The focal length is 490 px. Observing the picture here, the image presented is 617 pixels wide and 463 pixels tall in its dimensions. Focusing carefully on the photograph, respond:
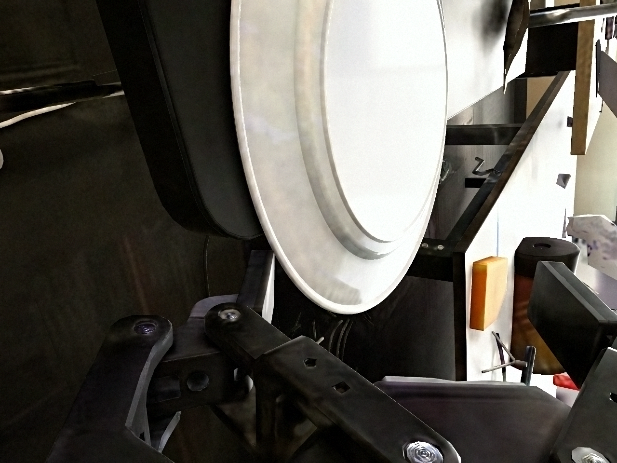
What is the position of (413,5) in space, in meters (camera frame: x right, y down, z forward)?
(0.045, -0.097, 0.212)

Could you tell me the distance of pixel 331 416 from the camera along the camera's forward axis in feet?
0.272

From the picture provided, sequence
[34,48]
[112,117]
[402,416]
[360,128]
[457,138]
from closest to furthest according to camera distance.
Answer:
[402,416], [360,128], [34,48], [112,117], [457,138]

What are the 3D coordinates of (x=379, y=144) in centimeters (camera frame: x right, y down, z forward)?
(2.8, -3.4, 19.6)

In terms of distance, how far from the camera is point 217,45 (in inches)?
5.22

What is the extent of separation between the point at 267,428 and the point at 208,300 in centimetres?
4.3

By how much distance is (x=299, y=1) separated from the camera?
0.150m

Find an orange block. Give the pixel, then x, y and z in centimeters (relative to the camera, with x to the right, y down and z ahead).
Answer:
[487,303], at (36.1, 14.5, 99.5)

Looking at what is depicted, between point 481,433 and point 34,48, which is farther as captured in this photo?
point 34,48

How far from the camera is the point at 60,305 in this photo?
2.838 feet

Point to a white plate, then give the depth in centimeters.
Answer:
(327, 106), 15.8 centimeters

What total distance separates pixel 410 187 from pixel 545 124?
1.696m

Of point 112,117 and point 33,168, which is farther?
point 112,117

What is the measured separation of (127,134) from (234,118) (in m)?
0.888

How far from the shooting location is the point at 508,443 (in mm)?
86

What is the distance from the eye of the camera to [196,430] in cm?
118.8

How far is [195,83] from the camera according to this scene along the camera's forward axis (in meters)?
0.127

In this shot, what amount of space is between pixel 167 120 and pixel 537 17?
47.0 centimetres

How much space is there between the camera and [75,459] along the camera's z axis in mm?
77
